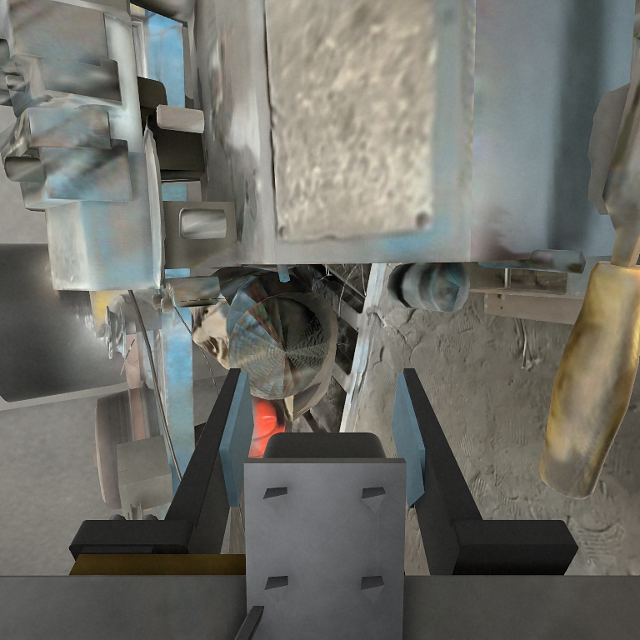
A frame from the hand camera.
Operator: What is the direct line distance between the thin wire @ (177, 472) and the surface at (488, 178)? Give it in millimeters.
Robot: 498
Operator: What is the direct line distance between the surface at (196, 637) and the surface at (155, 157)? Give it in millimeters.
Robot: 252
Operator: What is the direct line distance between the surface at (255, 345) and the surface at (618, 177)? Give it in millimeters.
Robot: 227
Operator: What is the direct line distance between the surface at (8, 328) and the surface at (547, 493)? Give it in millimeters.
Robot: 1696
Operator: Which of these is closer to the viewer: the thin wire @ (177, 472) or the surface at (618, 177)?
Robot: surface at (618, 177)
Operator: Going by depth from the camera, is the surface at (255, 345) the nearer one relative to the surface at (8, 328)?
Robot: yes
Operator: Need to know if the surface at (547, 493) is further from the camera than the surface at (488, 178).
Robot: yes
Operator: How far is the surface at (155, 157) from where the picture was taken? Give it in millimeters.
Robot: 252
